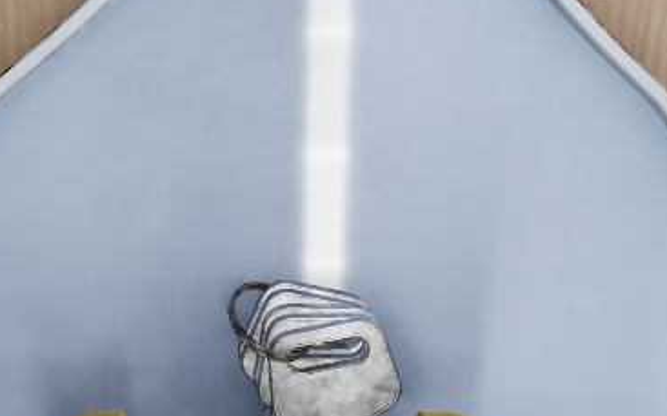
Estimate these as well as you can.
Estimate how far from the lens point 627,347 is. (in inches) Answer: About 6.4in.
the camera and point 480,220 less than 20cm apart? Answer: Yes.
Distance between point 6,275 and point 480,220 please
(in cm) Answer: About 9.2cm.
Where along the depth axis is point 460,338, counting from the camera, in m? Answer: About 0.157m.
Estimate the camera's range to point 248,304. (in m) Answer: About 0.149m.
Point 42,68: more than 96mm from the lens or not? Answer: Yes.
